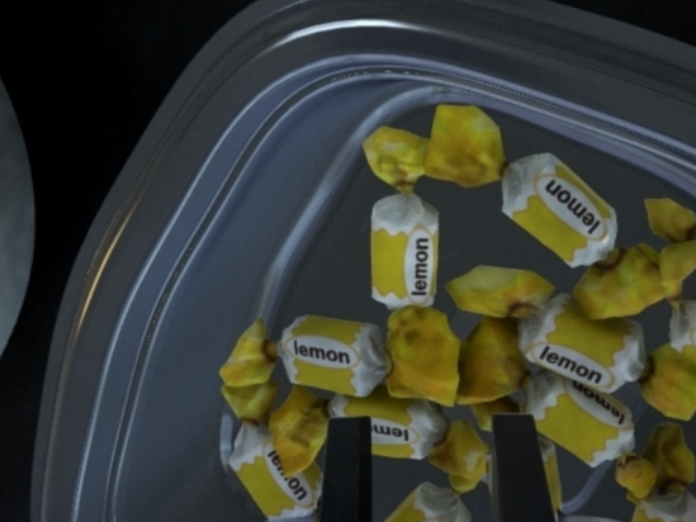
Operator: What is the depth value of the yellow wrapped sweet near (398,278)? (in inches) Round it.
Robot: 8 in
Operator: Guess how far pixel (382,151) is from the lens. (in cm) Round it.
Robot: 20 cm
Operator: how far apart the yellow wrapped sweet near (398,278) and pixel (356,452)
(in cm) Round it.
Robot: 6 cm
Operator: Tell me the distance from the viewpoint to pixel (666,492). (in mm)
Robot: 212 mm
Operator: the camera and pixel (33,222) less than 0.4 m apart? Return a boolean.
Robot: true
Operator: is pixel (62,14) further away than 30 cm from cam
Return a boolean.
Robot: false
